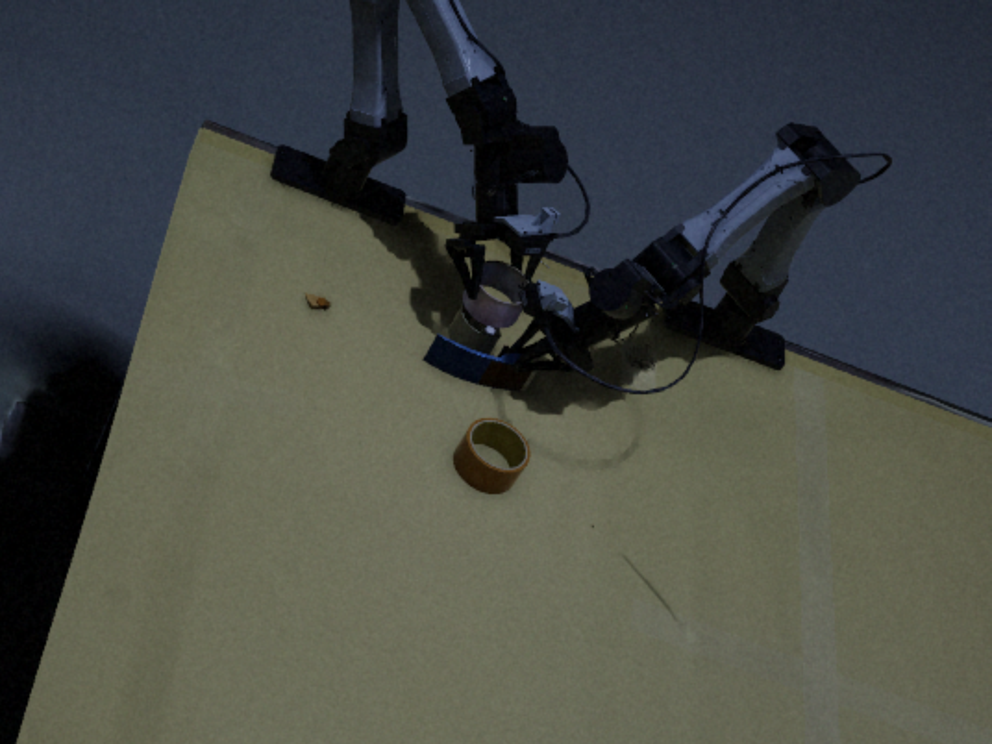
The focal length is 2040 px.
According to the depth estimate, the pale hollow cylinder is 2.74 meters from the camera.
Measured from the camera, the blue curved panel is 2.75 meters away.
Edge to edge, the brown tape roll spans 0.09 meters.
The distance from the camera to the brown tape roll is 2.70 meters.
